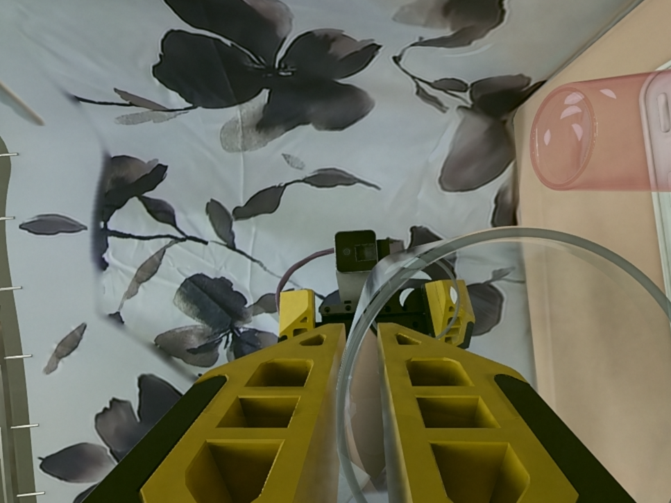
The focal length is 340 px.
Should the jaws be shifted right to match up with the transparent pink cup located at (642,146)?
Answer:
Yes.
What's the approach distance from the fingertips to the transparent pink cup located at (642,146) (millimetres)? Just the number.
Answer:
117
